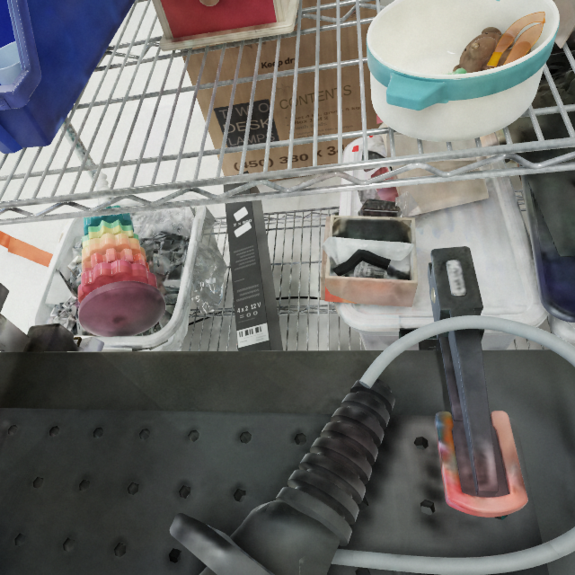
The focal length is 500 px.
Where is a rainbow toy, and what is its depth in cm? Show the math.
Position in the image: (101, 319)
Opposite edges: (78, 309), (166, 309)
Apparent span = 166 - 78 = 88 px
Physical span ≈ 15.4 cm
Depth = focal length · physical span / apparent span = 500 · 15.4 / 88 = 87.5 cm
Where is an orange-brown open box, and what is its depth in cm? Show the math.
Position in the image: (397, 287)
Opposite edges: (321, 259), (416, 262)
Apparent span = √((416 - 321)² + (262 - 259)²) = 95 px
Physical span ≈ 13.9 cm
Depth = focal length · physical span / apparent span = 500 · 13.9 / 95 = 73.2 cm
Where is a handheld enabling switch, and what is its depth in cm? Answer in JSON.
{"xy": [340, 467], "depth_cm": 18.6}
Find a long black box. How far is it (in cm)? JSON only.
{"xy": [254, 263], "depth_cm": 98.4}
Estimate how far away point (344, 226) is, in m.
0.801
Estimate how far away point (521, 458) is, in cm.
20.0
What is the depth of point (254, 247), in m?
1.003
